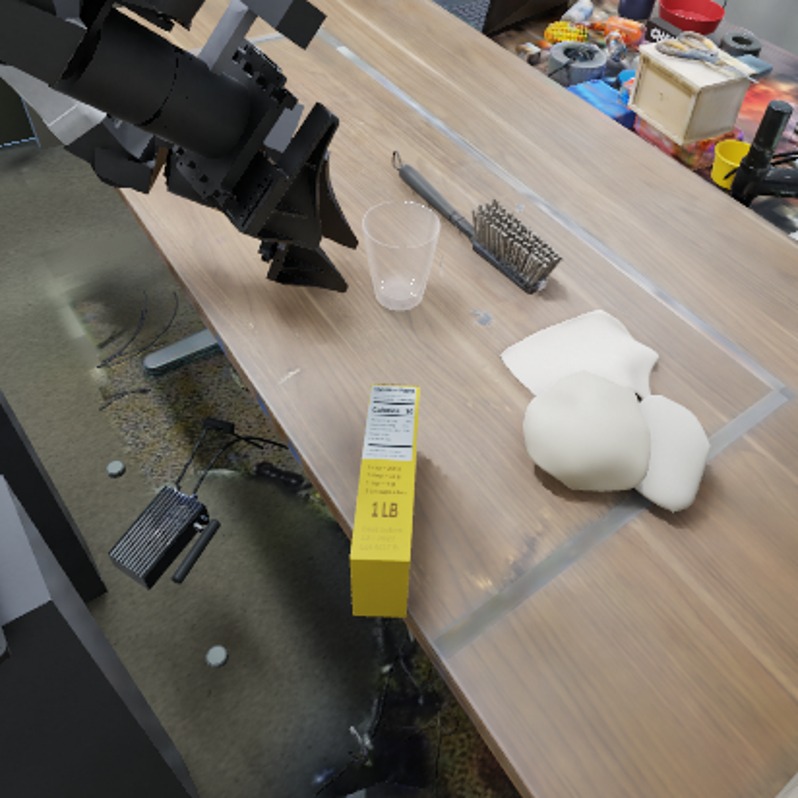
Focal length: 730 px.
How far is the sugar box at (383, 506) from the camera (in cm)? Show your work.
Actual size: about 18.9 cm
Edges: (377, 615), (390, 383)
Size in the image = sqrt((390 - 377)^2 + (615 - 383)^2) = 232 px
Depth = focal length * actual size / size in the image = 730 * 18.9 / 232 = 59.5 cm
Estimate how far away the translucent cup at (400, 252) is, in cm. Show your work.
Actual size: about 12.2 cm
Edges: (400, 201), (400, 309)
Size in the image = 309 - 201 = 108 px
Depth = focal length * actual size / size in the image = 730 * 12.2 / 108 = 82.5 cm
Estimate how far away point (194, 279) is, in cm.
84.6
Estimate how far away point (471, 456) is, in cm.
71.2
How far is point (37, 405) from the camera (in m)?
1.736
